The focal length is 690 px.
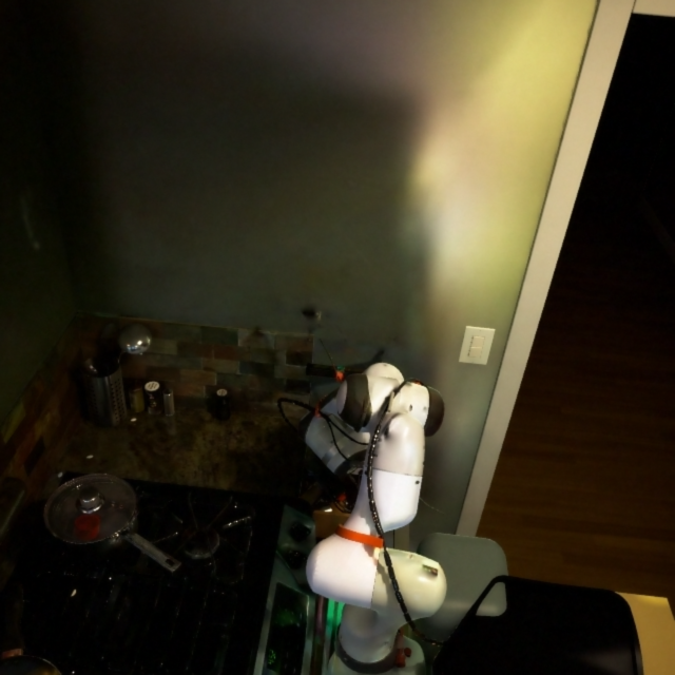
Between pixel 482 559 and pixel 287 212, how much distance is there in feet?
2.95

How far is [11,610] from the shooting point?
133.2 cm

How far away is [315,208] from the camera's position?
1624 mm

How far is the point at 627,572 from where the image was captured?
108.12 inches

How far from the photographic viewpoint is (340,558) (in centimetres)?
122.2

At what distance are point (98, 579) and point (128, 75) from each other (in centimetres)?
109.2

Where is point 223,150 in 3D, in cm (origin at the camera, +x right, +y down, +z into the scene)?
(-25.9, -42.3, 155.7)

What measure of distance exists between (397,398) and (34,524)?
949mm

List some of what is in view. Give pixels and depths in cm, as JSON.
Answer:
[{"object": "ladle", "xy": [138, 343], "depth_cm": 178.2}, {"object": "metal utensil holder", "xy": [107, 390], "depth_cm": 183.8}, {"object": "cookware", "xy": [71, 518], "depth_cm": 144.9}, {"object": "stove grate", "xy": [250, 524], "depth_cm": 163.5}]

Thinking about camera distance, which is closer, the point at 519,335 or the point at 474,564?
the point at 474,564

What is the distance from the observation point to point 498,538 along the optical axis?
2835mm

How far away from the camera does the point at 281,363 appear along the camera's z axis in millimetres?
1887

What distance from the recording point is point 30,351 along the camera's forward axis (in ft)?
5.28

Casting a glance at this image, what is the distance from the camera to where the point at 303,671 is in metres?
1.45

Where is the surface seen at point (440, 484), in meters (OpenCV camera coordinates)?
(0.320, 0.457, 2.142)

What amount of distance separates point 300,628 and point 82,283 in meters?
1.01

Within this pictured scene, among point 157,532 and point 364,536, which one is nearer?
point 364,536

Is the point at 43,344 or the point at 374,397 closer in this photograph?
the point at 374,397
